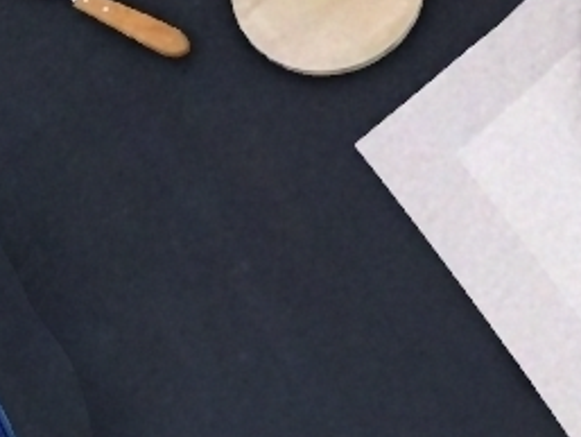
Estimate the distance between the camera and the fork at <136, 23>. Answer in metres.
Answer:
0.421 m.
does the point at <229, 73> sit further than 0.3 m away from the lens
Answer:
Yes.
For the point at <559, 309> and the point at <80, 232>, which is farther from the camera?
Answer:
The point at <80, 232>.
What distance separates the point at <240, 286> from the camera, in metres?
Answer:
0.394 m.
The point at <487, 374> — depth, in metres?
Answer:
0.355 m.
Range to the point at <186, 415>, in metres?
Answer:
0.390 m.
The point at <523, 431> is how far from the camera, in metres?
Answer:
0.346 m.
